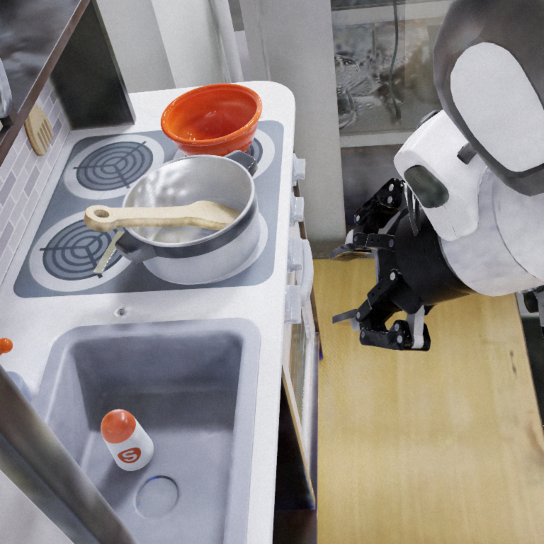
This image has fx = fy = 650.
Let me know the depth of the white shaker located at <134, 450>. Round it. ~54 centimeters.
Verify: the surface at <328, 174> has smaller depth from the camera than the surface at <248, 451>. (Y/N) N.
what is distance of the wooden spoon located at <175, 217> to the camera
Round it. ~59 centimeters.
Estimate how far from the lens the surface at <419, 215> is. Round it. ~45 centimeters.
